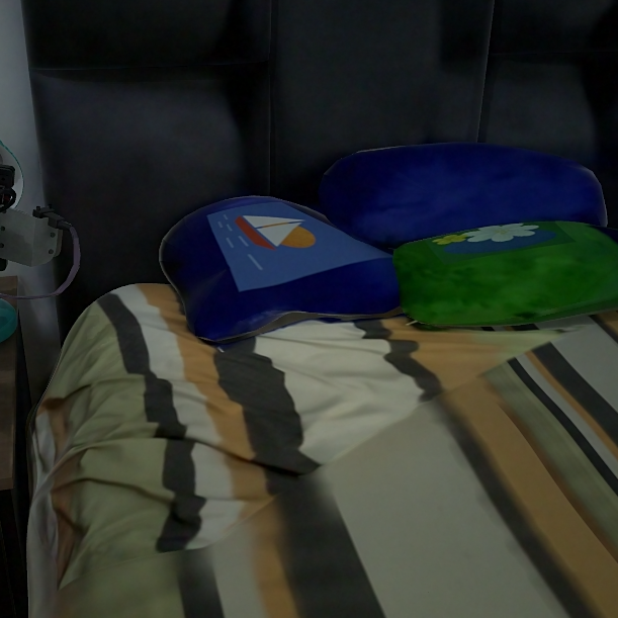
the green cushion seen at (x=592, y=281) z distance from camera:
46.6 inches
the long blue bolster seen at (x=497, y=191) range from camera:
49.6 inches
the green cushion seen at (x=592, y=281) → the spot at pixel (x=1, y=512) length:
30.3 inches
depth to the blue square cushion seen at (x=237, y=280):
46.2 inches
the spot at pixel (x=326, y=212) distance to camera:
50.8 inches
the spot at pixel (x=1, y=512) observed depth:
40.1 inches
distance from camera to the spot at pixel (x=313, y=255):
47.7 inches
